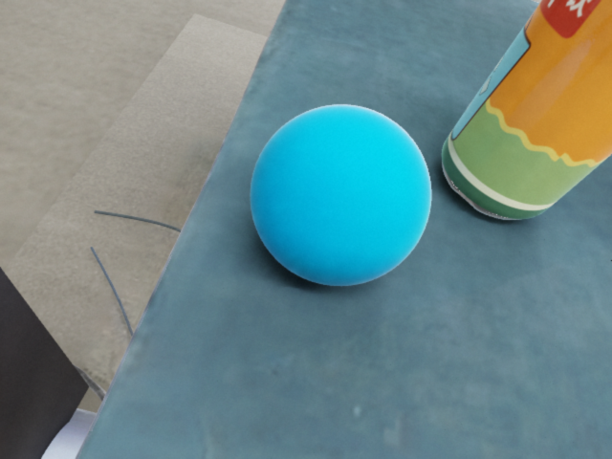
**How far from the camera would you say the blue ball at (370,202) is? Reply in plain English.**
It's roughly 4.5 in from the lens.

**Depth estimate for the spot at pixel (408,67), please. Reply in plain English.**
The spot at pixel (408,67) sits about 10.7 in away.

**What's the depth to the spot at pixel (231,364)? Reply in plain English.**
Around 5.2 in.

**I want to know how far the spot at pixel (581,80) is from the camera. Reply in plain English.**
Its depth is about 5.5 in.

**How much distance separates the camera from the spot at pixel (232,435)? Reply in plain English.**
Estimated at 4.8 in.

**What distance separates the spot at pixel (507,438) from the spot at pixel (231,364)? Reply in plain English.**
About 3.9 in.

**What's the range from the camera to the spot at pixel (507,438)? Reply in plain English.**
The spot at pixel (507,438) sits about 5.5 in away.

